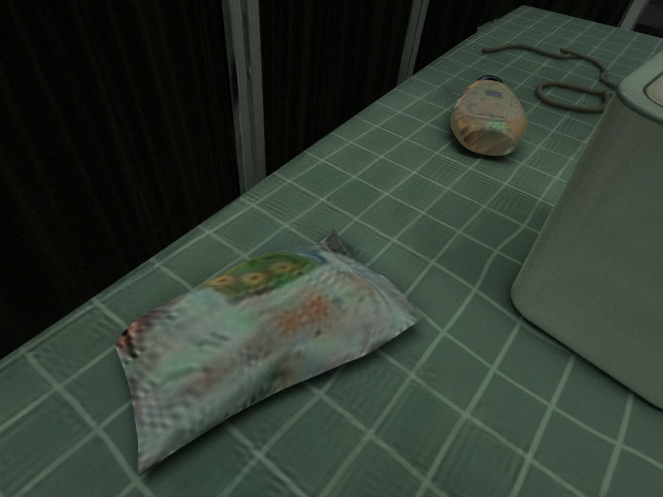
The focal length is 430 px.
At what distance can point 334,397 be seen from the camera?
0.26m

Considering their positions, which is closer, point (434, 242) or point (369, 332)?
point (369, 332)

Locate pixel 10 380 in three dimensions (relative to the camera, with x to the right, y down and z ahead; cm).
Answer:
(-19.3, 8.0, 25.6)

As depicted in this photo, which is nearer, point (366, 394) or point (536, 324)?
point (366, 394)

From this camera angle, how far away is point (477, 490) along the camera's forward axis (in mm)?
230

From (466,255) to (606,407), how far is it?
14.2 cm

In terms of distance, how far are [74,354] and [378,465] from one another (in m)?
0.20

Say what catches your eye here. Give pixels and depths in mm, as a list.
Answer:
- white snack bag [333,324]: 257 mm
- beige bottle [499,113]: 445 mm

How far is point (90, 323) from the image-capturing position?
28.7 cm

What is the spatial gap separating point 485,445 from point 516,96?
0.48m

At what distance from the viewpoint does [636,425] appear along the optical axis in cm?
26.1

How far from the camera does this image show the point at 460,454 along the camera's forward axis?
243mm

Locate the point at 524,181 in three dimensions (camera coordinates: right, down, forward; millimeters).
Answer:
(197, -68, 434)

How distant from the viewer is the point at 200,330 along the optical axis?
0.25m

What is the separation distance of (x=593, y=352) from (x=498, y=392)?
71mm

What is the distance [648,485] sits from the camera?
0.24 metres

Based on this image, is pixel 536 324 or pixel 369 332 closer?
pixel 369 332

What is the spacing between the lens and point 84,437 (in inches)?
9.30
